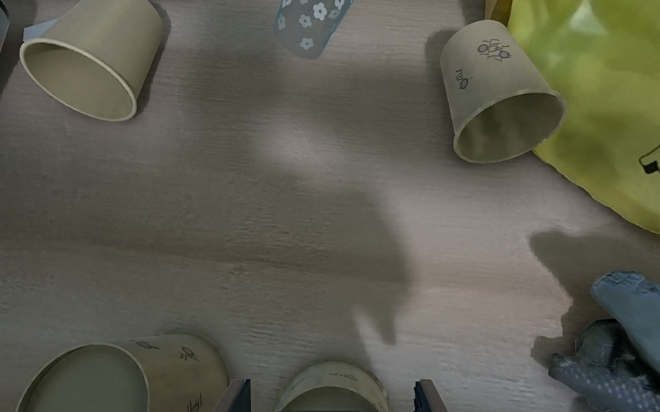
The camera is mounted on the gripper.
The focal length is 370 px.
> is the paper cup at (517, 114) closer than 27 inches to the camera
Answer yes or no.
yes
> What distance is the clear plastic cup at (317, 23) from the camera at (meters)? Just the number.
0.284
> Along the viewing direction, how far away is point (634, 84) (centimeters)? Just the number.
22.3
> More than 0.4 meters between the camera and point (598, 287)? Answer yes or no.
no
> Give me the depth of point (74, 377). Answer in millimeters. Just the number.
157
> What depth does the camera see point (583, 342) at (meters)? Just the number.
0.215
